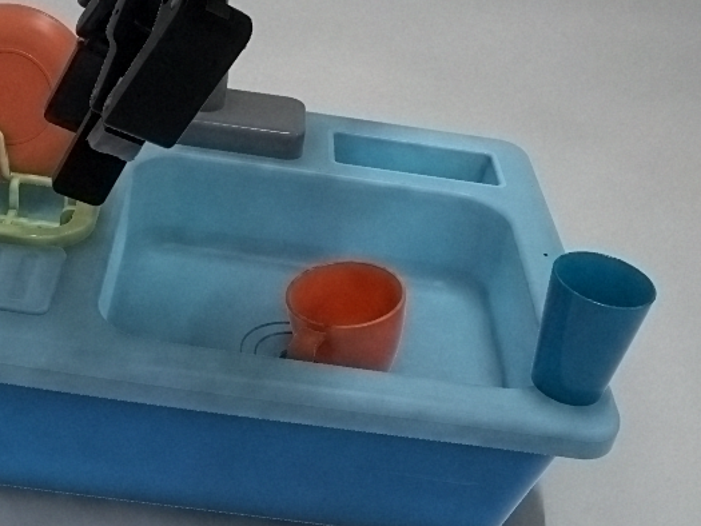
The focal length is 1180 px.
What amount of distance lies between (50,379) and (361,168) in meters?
0.24

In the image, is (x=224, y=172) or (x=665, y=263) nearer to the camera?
(x=224, y=172)

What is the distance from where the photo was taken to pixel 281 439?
0.50 metres

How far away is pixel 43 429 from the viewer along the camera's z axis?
0.50 metres

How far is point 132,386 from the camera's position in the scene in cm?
46.3

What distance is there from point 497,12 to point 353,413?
791 millimetres

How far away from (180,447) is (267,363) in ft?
0.20

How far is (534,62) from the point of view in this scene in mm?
1092

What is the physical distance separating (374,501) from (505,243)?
166 millimetres

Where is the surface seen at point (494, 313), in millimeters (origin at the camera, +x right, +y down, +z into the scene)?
(75, 26, 629)

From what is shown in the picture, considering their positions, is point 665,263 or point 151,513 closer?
point 151,513

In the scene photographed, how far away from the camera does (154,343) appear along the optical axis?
18.67 inches

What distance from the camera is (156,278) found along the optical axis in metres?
0.62

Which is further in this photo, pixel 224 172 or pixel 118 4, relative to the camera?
pixel 224 172

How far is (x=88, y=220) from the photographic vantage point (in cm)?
53.0

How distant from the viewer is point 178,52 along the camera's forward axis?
38.7 centimetres

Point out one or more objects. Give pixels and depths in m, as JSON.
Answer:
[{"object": "blue cup", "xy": [594, 318], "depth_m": 0.466}]

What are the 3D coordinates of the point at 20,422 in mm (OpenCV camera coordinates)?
(-141, 69, 495)
